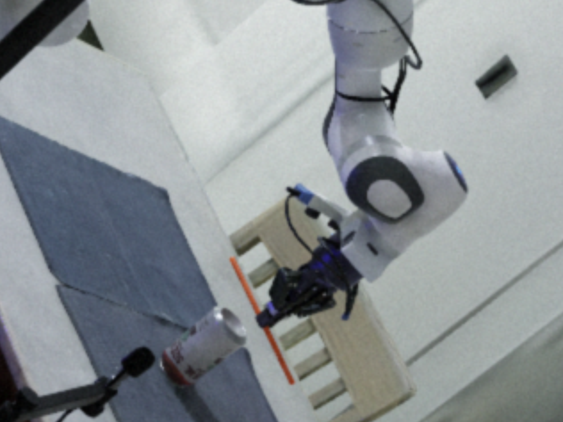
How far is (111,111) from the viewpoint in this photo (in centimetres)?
353.0

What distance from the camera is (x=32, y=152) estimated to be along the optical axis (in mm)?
3177

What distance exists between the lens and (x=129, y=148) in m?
3.48

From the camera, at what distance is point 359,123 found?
9.538 ft

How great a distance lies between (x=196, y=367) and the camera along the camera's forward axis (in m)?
3.01

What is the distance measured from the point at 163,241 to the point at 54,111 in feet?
0.87

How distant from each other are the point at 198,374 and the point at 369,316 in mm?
535

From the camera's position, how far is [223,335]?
117.65 inches

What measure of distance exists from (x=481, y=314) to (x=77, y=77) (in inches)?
57.50

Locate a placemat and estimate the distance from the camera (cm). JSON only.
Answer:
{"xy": [134, 250], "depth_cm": 323.2}

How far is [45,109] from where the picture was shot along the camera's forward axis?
10.904 feet

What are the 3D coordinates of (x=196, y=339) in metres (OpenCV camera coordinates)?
(-0.119, 0.180, 3.005)

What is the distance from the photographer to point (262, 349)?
11.065 ft

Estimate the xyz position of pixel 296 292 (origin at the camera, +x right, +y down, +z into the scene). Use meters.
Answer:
(0.021, 0.114, 2.988)
